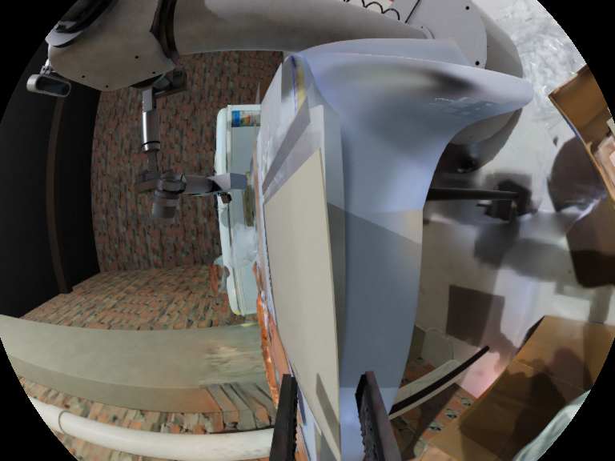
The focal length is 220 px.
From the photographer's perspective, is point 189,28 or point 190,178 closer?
point 189,28

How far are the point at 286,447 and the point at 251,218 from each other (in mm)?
743

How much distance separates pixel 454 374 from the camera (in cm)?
47.9

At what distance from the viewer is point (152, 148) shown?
61.3 centimetres

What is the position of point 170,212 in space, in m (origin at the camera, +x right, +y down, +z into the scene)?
(-0.314, -0.041, 0.447)

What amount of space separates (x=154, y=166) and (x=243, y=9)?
586 mm

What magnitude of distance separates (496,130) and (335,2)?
0.538 metres

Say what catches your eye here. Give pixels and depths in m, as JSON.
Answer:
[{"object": "long white slab", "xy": [223, 225], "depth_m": 0.973}]

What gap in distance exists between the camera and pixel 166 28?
9.46 inches

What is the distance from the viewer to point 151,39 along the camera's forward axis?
0.743 feet

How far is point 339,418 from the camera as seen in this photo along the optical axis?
77 mm

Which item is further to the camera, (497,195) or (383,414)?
(497,195)

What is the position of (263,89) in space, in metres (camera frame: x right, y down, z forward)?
(-0.358, -1.160, 1.566)

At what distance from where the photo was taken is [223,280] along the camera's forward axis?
3.318 ft

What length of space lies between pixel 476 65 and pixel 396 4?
1.328ft

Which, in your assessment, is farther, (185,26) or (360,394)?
(185,26)

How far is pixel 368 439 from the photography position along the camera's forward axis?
0.065 m

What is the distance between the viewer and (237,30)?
0.980ft
